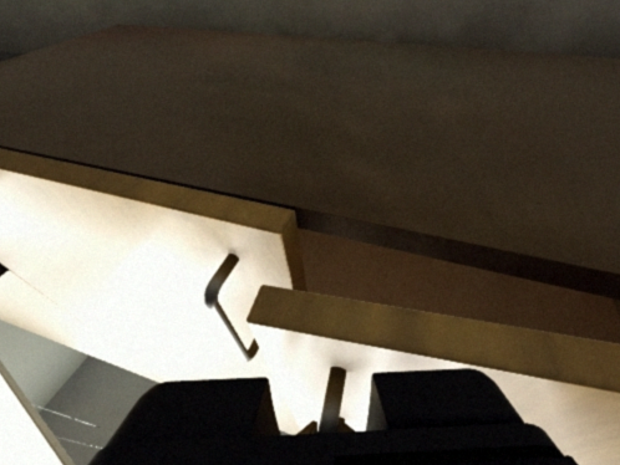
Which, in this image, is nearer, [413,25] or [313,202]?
[313,202]

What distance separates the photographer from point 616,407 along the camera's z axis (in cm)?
10.2

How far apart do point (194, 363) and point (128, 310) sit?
16.1 centimetres

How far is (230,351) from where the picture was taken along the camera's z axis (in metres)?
0.37

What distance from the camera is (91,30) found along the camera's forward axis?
543mm

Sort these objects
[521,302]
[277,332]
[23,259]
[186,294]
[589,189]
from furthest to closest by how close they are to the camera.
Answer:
[521,302] → [23,259] → [186,294] → [589,189] → [277,332]

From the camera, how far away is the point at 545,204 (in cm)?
15.7

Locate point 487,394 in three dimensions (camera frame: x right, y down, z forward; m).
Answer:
(0.027, 0.024, 0.042)

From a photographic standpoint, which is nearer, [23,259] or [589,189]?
[589,189]

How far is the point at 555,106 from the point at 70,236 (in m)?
0.43

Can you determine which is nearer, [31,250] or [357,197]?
[357,197]

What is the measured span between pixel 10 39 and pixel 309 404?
870mm

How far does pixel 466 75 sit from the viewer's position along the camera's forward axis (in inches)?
11.41

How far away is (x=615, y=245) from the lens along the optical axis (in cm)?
13.4

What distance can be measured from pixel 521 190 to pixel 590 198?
3.7 centimetres

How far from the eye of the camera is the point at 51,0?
531 millimetres

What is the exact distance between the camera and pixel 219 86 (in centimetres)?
30.5

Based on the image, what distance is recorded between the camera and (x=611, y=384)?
9.5 centimetres

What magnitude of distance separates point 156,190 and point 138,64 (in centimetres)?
26.5

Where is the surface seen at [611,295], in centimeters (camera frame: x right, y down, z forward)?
(14.8, 3.1, 13.2)

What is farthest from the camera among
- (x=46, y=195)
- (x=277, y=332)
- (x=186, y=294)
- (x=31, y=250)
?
(x=31, y=250)

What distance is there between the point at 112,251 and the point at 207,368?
0.30 meters

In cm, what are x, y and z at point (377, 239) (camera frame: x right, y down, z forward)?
(4.0, 0.4, 16.6)
